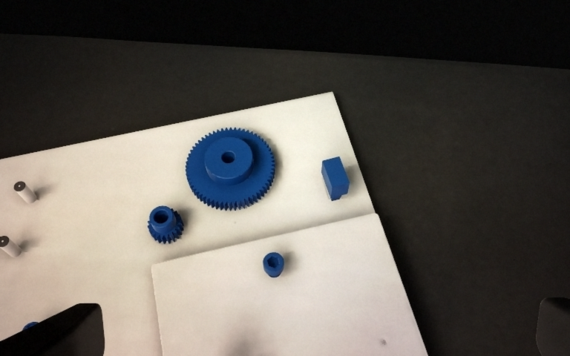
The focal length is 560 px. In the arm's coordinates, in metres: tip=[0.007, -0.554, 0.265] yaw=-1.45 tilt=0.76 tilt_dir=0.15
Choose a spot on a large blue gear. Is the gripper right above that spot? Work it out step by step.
Large blue gear: pixel (233, 180)
Where the gripper would land: below the picture
Offset right in the picture ≈ -0.042 m
Offset up in the picture ≈ 0.150 m
Picture right, in the arm's axes = (cos(yaw), sin(yaw)) = (cos(-1.45), sin(-1.45)) = (0.121, -0.993)
Picture up, in the arm's axes = (-sin(yaw), cos(yaw)) = (0.993, 0.121)
Move = offset right × picture right + offset up × picture up = -0.042 × (0.121, -0.993) + 0.150 × (0.993, 0.121) = (0.144, 0.060) m
Target = tip + move = (0.007, -0.554) + (0.144, 0.060) = (0.151, -0.494) m
Distance to move = √(0.144² + 0.060²) = 0.156 m
Lined up (within 0.02 m)? 0.156 ≥ 0.02, so no
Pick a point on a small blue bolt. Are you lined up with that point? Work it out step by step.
Small blue bolt: pixel (275, 265)
Where the gripper would land: below the picture
Offset right in the picture ≈ -0.014 m
Offset up in the picture ≈ 0.087 m
Picture right, in the arm's axes = (cos(yaw), sin(yaw)) = (cos(-1.45), sin(-1.45)) = (0.121, -0.993)
Picture up, in the arm's axes = (-sin(yaw), cos(yaw)) = (0.993, 0.121)
Move = offset right × picture right + offset up × picture up = -0.014 × (0.121, -0.993) + 0.087 × (0.993, 0.121) = (0.085, 0.024) m
Target = tip + move = (0.007, -0.554) + (0.085, 0.024) = (0.092, -0.530) m
Distance to move = √(0.085² + 0.024²) = 0.088 m
Lined up (within 0.02 m)? 0.088 ≥ 0.02, so no
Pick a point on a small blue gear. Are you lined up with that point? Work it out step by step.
Small blue gear: pixel (159, 227)
Where the gripper would land: below the picture
Offset right in the picture ≈ -0.088 m
Offset up in the picture ≈ 0.115 m
Picture right, in the arm's axes = (cos(yaw), sin(yaw)) = (cos(-1.45), sin(-1.45)) = (0.121, -0.993)
Picture up, in the arm's axes = (-sin(yaw), cos(yaw)) = (0.993, 0.121)
Move = offset right × picture right + offset up × picture up = -0.088 × (0.121, -0.993) + 0.115 × (0.993, 0.121) = (0.104, 0.101) m
Target = tip + move = (0.007, -0.554) + (0.104, 0.101) = (0.111, -0.453) m
Distance to move = √(0.104² + 0.101²) = 0.145 m
Lined up (within 0.02 m)? 0.145 ≥ 0.02, so no
